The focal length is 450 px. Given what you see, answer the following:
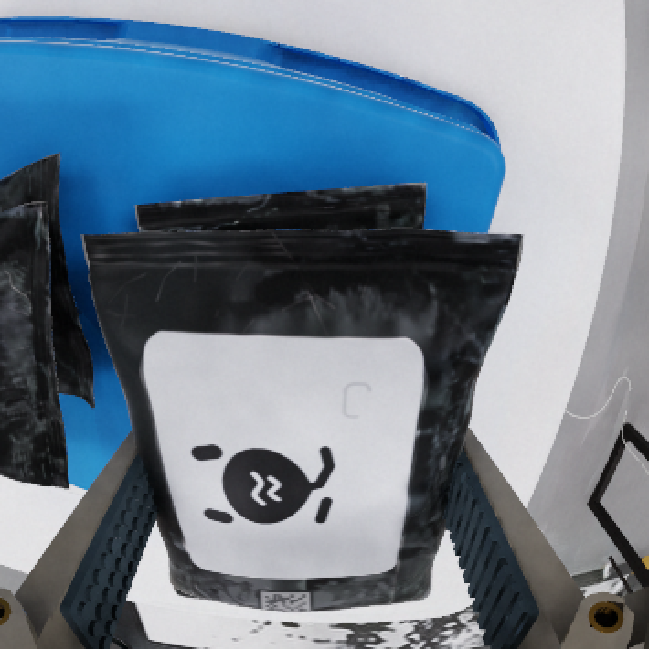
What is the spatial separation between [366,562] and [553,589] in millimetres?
53

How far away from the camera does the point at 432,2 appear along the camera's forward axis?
178mm

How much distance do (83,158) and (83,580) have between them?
0.128 m

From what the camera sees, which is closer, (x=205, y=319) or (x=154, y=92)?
(x=205, y=319)

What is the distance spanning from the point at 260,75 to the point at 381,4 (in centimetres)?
10.8

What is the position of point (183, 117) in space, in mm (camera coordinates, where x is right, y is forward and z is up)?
(-44, 125, 65)

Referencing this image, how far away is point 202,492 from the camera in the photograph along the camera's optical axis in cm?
9.1

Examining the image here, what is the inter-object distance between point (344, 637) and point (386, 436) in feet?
6.462

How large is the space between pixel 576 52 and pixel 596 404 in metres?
1.273

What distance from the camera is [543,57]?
188 mm

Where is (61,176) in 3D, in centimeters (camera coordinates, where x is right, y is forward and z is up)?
(-9.1, 12.9, 5.0)

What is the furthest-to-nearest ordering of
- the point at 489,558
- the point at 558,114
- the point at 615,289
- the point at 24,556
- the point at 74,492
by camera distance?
the point at 615,289, the point at 24,556, the point at 74,492, the point at 558,114, the point at 489,558

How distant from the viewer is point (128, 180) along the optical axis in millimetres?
131

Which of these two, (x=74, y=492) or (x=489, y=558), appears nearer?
(x=489, y=558)

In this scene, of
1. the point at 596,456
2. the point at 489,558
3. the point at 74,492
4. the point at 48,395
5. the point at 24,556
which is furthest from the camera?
the point at 596,456

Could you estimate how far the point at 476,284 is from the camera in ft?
0.257

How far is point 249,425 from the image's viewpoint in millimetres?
84

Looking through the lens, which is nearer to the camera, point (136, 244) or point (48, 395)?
point (136, 244)

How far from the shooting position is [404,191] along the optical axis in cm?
12.2

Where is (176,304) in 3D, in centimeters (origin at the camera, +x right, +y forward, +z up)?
(-2.8, 8.2, 0.4)

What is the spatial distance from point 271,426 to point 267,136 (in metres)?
0.090

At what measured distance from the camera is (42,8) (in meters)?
0.165

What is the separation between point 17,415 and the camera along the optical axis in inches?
4.24
